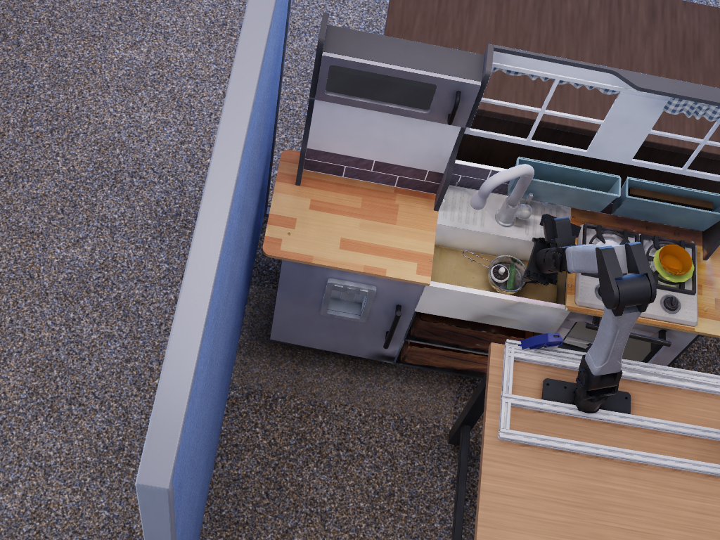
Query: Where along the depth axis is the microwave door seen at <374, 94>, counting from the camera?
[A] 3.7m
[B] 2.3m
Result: [B] 2.3m
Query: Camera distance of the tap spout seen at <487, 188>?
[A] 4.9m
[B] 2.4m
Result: [B] 2.4m
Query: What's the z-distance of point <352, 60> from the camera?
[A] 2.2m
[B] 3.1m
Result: [A] 2.2m
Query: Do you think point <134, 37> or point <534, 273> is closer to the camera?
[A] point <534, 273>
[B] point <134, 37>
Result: [A] point <534, 273>
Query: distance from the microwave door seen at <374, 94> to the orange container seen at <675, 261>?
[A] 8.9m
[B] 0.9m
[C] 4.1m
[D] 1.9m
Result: [B] 0.9m
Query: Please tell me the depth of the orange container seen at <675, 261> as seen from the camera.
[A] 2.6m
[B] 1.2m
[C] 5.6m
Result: [A] 2.6m
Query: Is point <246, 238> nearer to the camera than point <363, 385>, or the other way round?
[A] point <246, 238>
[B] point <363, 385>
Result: [A] point <246, 238>
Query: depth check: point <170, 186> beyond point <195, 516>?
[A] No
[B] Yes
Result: [B] Yes
